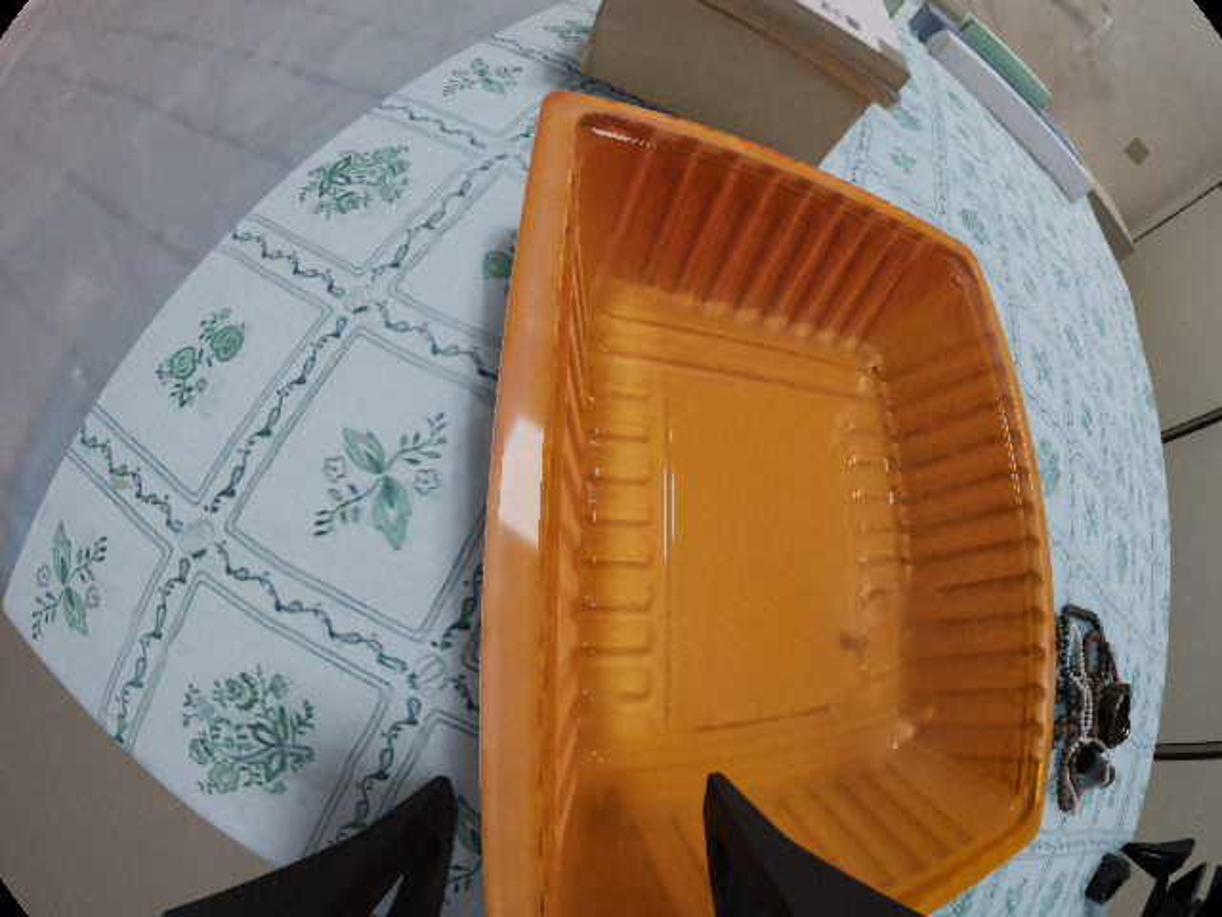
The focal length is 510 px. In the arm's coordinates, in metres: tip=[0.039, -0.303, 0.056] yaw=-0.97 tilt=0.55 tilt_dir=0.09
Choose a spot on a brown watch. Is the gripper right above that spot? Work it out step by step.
Brown watch: at (1106, 713)
Where the gripper would land: (561, 774)
Offset right in the image ≈ 0.389 m
Offset up in the image ≈ -0.071 m (as if seen from straight overhead; perspective puts the point's pixel above the landing spot)
Image right, in the arm's axes = (cos(yaw), sin(yaw)) = (cos(-0.97), sin(-0.97)) = (0.565, -0.825)
Image up, in the arm's axes = (-sin(yaw), cos(yaw)) = (0.825, 0.565)
Move = offset right * image right + offset up * image up = 0.389 * (0.565, -0.825) + (-0.071) * (0.825, 0.565) = (0.161, -0.361) m
New position = tip + move = (0.039, -0.303) + (0.161, -0.361) = (0.200, -0.664) m
Distance to move = sqrt(0.161^2 + (-0.361)^2) = 0.395 m
Lined up (within 0.02 m)? 0.395 >= 0.02, so no
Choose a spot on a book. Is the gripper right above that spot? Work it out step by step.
Book: at (820, 56)
Where the gripper would land: (561, 774)
Offset right in the image ≈ 0.104 m
Offset up in the image ≈ 0.283 m
Image right, in the arm's axes = (cos(yaw), sin(yaw)) = (cos(-0.97), sin(-0.97)) = (0.565, -0.825)
Image up, in the arm's axes = (-sin(yaw), cos(yaw)) = (0.825, 0.565)
Move = offset right * image right + offset up * image up = 0.104 * (0.565, -0.825) + 0.283 * (0.825, 0.565) = (0.292, 0.074) m
New position = tip + move = (0.039, -0.303) + (0.292, 0.074) = (0.331, -0.229) m
Distance to move = sqrt(0.292^2 + 0.074^2) = 0.301 m
Lined up (within 0.02 m)? 0.301 >= 0.02, so no
